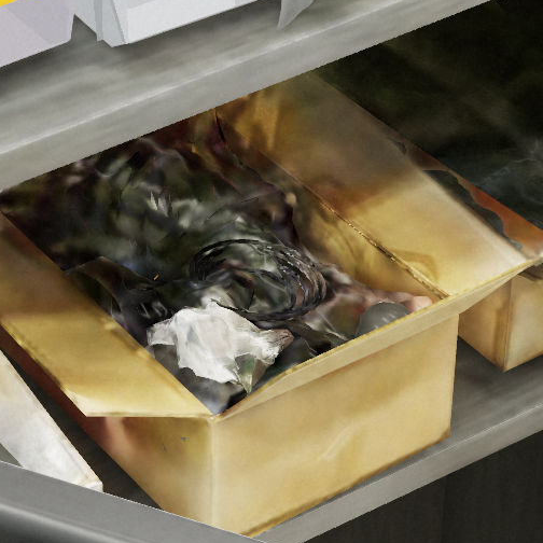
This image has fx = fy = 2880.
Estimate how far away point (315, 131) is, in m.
2.090
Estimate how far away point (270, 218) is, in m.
2.060
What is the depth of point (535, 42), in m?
2.181
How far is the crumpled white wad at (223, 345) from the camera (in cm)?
192.8
